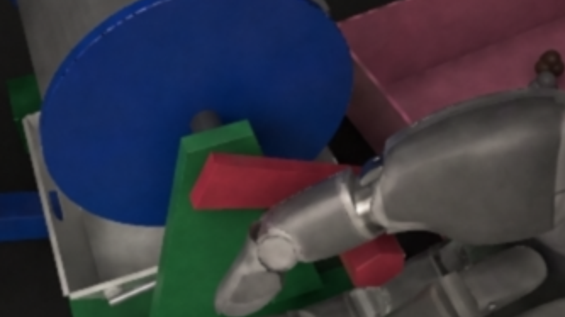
What's the camera depth reading for pixel (372,187)?
[A] 16 in [B] 26 in [C] 10 in [D] 42 in
C
What's the camera depth reading for pixel (559,189)?
[A] 6 in [B] 9 in
B
What's the camera depth reading for pixel (24,100)?
[A] 33 in [B] 17 in
B
What's the camera depth reading for pixel (94,248)?
[A] 10 in [B] 15 in [C] 24 in [D] 7 in
B
What's the camera depth reading for pixel (379,34)?
[A] 26 in [B] 17 in [C] 59 in [D] 39 in
B
What's the camera depth reading for pixel (350,29)?
[A] 65 in [B] 33 in [C] 17 in [D] 129 in
C
What's the camera depth reading for pixel (537,63)?
[A] 10 in [B] 18 in
B
